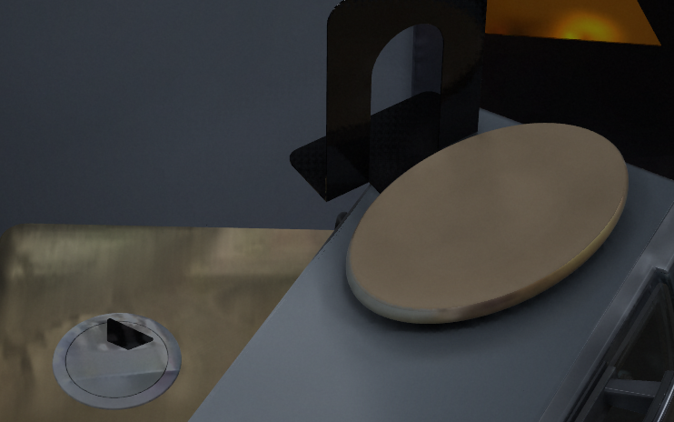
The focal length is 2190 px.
[INFO] line length the black bookend at x=371, y=146 to the round wooden board at x=445, y=214 (m): 0.09
[INFO] 3D distance between the point at x=369, y=47 and the point at x=299, y=280 (m): 0.15
[INFO] the black bookend at x=371, y=146 distance from viewpoint (m): 1.42
[INFO] the point at x=30, y=348 / the point at x=407, y=394 distance (m): 0.44
[INFO] the point at x=30, y=348 range from camera (m): 1.62
[INFO] the round wooden board at x=445, y=214 depth estimate (m): 1.35
